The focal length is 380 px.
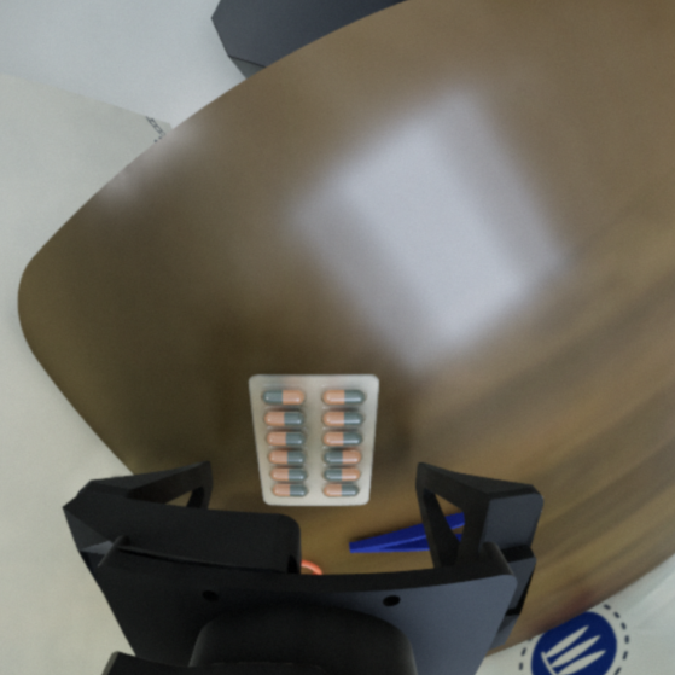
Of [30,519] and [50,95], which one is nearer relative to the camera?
[30,519]

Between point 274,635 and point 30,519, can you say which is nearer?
point 274,635

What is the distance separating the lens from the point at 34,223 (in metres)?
0.193

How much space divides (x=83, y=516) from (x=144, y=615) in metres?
0.033

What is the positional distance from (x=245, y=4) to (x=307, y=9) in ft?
0.348

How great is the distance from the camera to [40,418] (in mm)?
150

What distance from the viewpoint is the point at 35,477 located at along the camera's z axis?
0.131 m

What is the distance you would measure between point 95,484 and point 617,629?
0.542 metres

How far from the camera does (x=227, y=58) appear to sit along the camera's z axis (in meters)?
0.684

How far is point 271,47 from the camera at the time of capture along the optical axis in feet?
1.632

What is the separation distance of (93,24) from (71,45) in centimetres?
8.0

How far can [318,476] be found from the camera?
0.193 metres

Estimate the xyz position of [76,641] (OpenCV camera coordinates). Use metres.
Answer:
(-0.109, 0.131, 0.100)

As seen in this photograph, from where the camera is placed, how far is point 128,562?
0.071m

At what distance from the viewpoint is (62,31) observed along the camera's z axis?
0.590 meters

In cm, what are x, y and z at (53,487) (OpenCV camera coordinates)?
(-13.4, 7.3, 13.9)

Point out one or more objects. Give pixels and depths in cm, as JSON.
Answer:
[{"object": "blue tweezers", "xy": [394, 543], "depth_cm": 20.6}]

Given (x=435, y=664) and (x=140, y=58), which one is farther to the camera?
(x=140, y=58)
